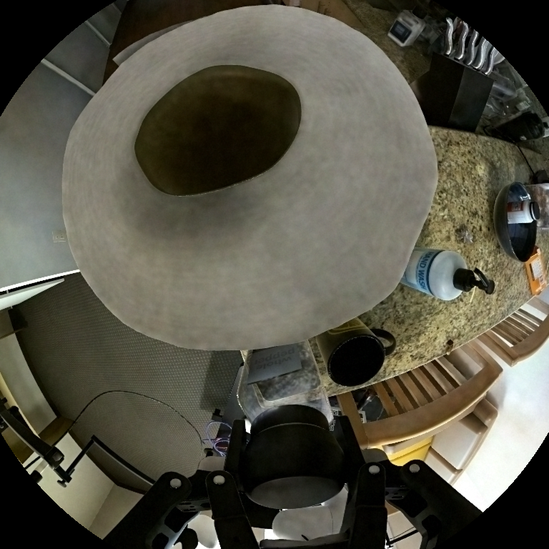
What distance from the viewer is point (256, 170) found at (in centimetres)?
16.1

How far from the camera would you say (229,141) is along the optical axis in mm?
104

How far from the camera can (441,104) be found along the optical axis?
295 mm

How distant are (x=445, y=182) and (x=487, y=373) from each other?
1.643 feet

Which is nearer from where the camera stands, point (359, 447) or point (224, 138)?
point (359, 447)

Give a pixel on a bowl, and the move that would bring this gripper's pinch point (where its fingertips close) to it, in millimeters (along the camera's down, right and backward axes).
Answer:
(520, 244), offset (-168, 617, -188)

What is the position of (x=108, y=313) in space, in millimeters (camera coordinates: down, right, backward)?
(314, -1341, -1385)

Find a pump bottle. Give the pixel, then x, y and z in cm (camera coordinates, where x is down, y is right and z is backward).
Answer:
(444, 267), at (-0.8, 21.0, -21.1)

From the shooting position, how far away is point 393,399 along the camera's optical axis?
0.63 m

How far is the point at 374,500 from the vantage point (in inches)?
1.70

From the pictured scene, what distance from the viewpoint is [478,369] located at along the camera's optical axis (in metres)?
0.86

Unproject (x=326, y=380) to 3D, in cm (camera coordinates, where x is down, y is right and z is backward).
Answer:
(20.1, 9.8, -37.1)

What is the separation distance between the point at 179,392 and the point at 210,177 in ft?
6.08

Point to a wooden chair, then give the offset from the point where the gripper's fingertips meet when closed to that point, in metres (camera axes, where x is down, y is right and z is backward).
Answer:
(423, 420), offset (0.246, 0.333, -0.231)

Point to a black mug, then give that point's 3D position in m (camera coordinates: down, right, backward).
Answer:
(363, 360), at (0.134, 0.139, -0.303)

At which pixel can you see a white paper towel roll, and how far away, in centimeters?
(233, 130), 9.3 centimeters

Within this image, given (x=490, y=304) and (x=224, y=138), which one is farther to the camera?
(x=490, y=304)

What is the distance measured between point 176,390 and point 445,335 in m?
1.82

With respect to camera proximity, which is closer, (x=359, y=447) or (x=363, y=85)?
(x=363, y=85)

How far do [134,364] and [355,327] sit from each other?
1.87m

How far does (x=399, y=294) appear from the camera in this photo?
0.34m

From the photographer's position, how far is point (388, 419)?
0.37m
